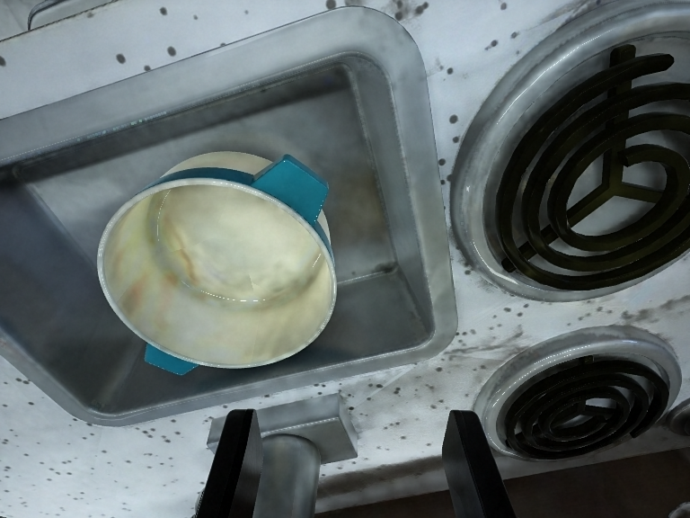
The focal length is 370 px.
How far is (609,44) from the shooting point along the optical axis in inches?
5.04

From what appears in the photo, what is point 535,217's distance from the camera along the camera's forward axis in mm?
156

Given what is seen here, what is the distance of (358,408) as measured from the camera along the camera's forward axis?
9.93 inches

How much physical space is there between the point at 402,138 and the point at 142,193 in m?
0.117

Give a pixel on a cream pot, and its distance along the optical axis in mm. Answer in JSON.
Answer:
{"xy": [225, 267], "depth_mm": 256}

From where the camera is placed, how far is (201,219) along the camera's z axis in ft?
0.773

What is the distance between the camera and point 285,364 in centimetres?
23.2

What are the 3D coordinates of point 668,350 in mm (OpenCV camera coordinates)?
(199, 56, 225)

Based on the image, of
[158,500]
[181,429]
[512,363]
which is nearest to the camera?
[512,363]

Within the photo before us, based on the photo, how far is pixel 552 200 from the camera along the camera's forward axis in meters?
0.155

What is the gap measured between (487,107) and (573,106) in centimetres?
2.9

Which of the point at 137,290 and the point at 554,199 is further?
the point at 137,290

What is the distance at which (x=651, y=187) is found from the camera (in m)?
0.162

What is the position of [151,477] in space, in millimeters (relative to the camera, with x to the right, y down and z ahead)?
(-153, 173, 288)

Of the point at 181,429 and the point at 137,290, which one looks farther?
the point at 181,429

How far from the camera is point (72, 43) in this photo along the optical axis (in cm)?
12.9

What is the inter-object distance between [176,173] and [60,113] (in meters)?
0.048

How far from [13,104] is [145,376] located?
0.602 feet
